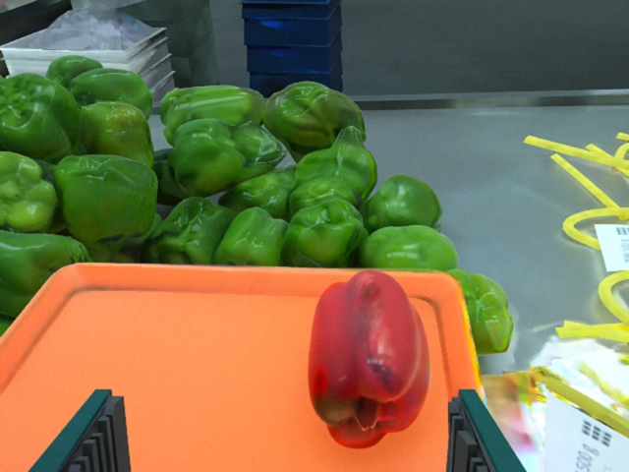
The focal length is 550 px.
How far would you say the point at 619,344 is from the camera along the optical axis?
1.574ft

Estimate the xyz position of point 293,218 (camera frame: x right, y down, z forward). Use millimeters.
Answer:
(-20, -17, 530)

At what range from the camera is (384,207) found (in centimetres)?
56.0

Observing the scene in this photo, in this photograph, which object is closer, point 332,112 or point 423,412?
point 423,412

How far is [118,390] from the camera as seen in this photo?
0.322 meters

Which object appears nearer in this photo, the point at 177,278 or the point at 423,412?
the point at 423,412

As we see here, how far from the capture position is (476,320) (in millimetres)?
422

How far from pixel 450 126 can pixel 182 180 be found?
1.553 ft

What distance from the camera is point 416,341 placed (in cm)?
27.3

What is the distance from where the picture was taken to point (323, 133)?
67.0 cm

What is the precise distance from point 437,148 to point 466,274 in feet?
1.335

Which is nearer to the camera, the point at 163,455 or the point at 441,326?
the point at 163,455

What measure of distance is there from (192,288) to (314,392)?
156 millimetres

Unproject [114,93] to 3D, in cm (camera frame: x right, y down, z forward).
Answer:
(-21.6, -15.3, 59.6)

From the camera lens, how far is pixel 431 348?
335 millimetres

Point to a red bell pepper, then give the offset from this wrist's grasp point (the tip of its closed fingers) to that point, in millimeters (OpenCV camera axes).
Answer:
[390,348], offset (43, 3, 118)

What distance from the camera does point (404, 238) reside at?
1.640ft

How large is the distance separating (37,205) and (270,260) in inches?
8.22
